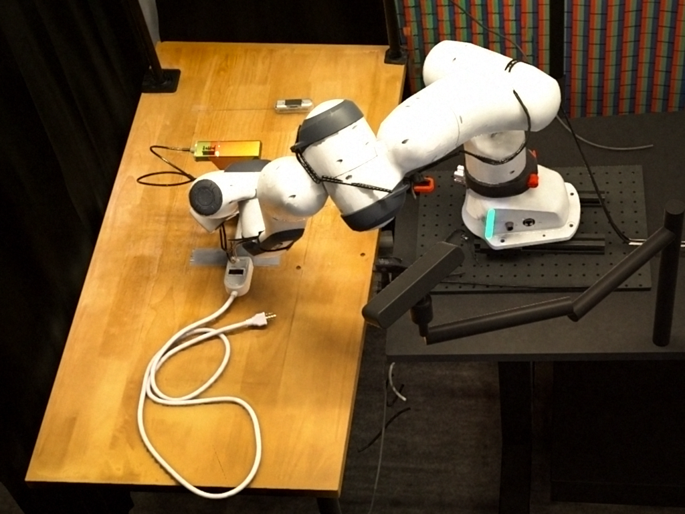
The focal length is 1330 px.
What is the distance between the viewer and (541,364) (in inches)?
132.89

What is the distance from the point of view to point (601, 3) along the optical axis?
9.975 ft

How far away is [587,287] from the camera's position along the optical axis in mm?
2466

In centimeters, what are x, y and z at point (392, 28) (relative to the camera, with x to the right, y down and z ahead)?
(11.2, -51.5, 299.6)

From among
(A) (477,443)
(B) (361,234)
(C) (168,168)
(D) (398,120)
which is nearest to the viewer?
(D) (398,120)

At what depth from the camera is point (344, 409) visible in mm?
2460

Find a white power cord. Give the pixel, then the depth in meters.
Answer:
(146,384), 2.539 meters

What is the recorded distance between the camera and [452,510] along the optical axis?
314.0 cm

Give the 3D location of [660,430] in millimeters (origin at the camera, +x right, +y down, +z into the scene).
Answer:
(714, 388, 2982)

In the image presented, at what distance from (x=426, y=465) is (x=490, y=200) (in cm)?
98.7

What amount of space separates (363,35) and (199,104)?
432 mm

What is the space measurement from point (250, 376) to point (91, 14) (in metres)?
0.910

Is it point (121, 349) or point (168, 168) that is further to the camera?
point (168, 168)

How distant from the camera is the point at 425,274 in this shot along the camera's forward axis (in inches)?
76.50

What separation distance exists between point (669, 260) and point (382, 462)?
1.244m

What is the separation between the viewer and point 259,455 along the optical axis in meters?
2.409

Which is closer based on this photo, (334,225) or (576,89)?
(334,225)

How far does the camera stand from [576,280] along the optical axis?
2483 millimetres
